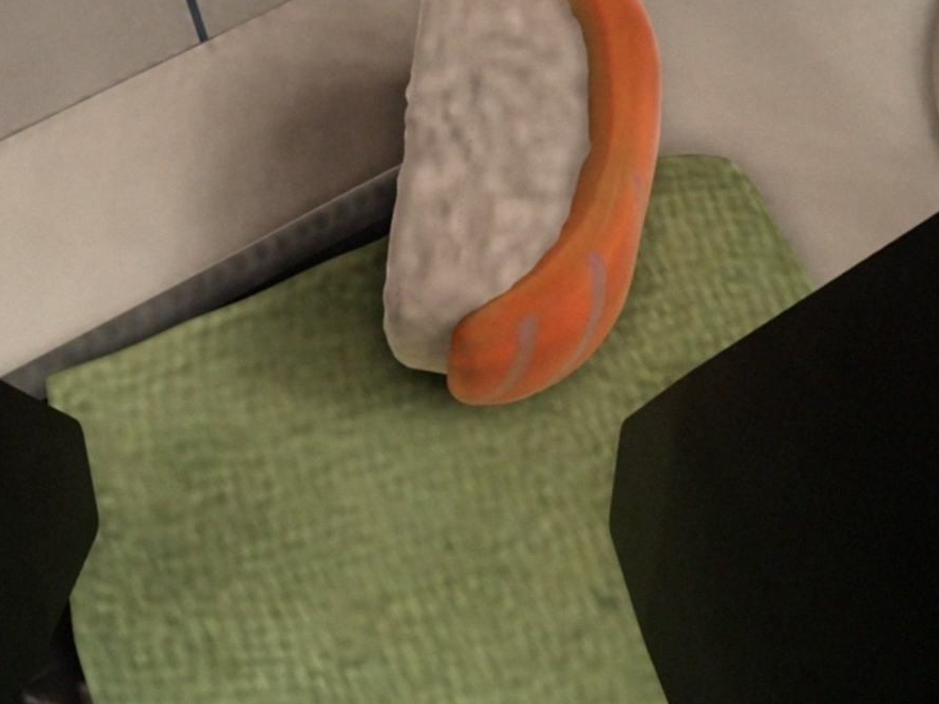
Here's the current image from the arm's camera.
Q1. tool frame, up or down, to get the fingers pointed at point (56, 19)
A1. up

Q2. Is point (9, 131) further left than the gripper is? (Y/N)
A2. Y

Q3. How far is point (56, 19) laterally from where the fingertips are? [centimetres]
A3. left by 4.4 centimetres

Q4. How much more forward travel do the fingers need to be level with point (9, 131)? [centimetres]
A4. about 7.7 centimetres

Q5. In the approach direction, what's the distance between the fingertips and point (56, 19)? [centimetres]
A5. about 6.9 centimetres

